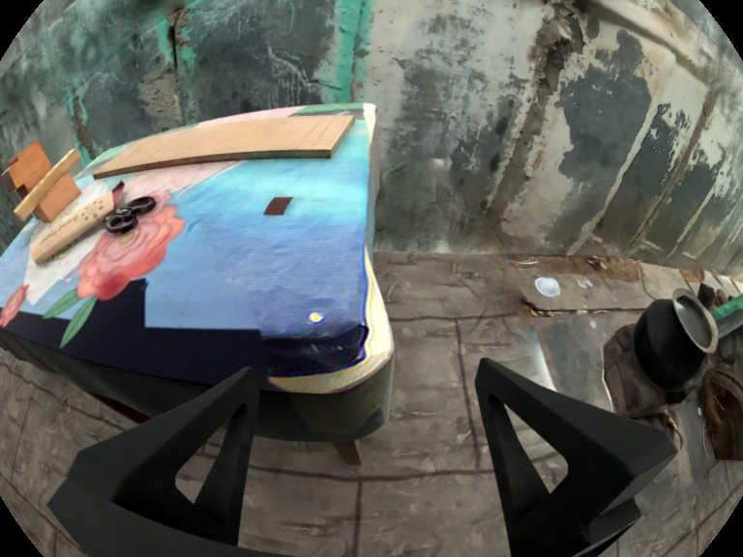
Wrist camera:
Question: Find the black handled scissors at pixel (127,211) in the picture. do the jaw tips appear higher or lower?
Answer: lower

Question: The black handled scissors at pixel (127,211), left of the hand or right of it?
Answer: left

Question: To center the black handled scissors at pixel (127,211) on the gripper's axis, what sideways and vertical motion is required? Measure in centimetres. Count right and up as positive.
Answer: [-34.9, 3.6]

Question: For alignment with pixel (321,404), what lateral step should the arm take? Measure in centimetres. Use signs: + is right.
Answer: -3.1

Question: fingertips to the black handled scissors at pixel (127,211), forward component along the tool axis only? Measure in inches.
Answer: 10.4

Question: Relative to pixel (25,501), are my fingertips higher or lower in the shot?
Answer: higher

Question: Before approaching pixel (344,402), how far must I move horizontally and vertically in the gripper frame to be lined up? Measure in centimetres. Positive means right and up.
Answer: [-1.4, -7.7]

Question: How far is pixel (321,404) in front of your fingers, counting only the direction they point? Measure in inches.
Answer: 2.2

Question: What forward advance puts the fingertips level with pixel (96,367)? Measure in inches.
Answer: 2.2

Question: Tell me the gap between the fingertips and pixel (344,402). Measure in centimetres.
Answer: 9.7

